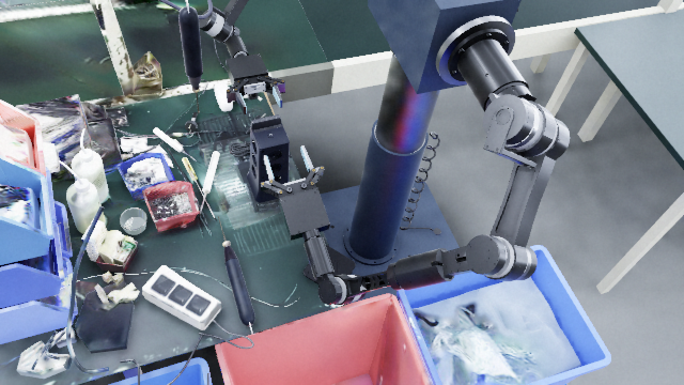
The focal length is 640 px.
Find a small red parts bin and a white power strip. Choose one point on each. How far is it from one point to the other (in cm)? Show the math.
Small red parts bin: pixel (179, 187), depth ≈ 164.2 cm
White power strip: pixel (183, 293), depth ≈ 145.3 cm
Difference in the image plane ≈ 25.0 cm
Depth difference = 164.2 - 145.3 = 18.9 cm
Straight-line distance = √(difference in the image plane² + depth difference²) = √(25.0² + 18.9²) = 31.3 cm
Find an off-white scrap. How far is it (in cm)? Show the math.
Position in the image: (128, 292)
Edge pixels: (112, 300), (136, 289)
Span in the image = √((136 - 112)² + (300 - 289)²) = 26 px
Actual span ≈ 5.8 cm
Distance = focal length · actual span / span in the image = 640 · 5.8 / 26 = 142.8 cm
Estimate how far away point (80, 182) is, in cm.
145.0
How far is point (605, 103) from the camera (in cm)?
275.5
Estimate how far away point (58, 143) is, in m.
1.565
